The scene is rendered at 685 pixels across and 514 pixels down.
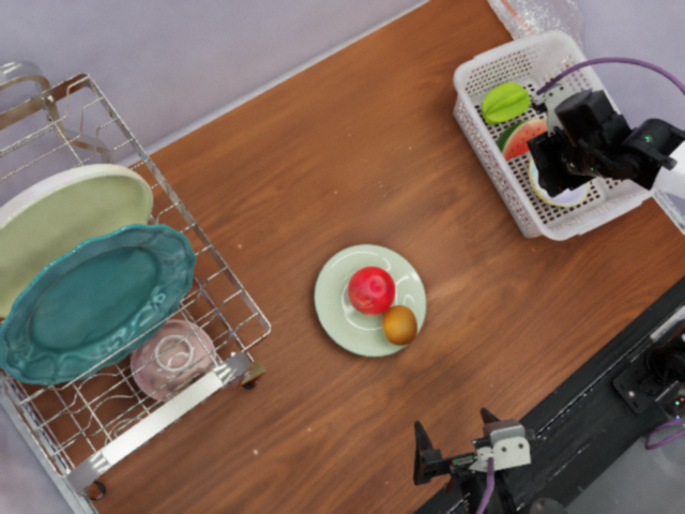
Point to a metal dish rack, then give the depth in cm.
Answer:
(100, 460), 66.0 cm

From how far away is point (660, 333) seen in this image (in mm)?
1308

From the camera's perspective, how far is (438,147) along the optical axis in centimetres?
132.9

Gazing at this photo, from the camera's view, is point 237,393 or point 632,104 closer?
point 237,393

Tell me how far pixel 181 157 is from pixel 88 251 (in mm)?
599

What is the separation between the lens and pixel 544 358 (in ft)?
4.09

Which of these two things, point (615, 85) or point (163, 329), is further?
point (615, 85)

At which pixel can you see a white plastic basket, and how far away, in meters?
(551, 47), 1.350 meters

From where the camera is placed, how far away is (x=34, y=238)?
2.295 ft

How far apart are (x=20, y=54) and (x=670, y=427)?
1134 mm

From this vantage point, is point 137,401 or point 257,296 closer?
point 137,401

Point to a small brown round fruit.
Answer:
[399, 331]

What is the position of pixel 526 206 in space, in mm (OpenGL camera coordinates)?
(300, 83, -1205)

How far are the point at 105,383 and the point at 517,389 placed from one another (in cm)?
65.3

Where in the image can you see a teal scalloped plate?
[84,297]

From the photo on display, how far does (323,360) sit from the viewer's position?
116.2cm

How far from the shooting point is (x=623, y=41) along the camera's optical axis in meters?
1.35

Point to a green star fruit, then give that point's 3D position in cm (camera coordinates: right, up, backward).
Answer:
[497,111], at (27.9, 26.1, -132.7)

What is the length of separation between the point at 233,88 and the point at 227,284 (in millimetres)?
331

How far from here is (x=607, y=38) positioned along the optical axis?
4.507 feet

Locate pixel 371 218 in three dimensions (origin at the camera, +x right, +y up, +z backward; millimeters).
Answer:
(50, 65, -1256)

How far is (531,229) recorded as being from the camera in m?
1.27

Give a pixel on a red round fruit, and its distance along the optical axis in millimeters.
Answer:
(362, 288), 1136 millimeters
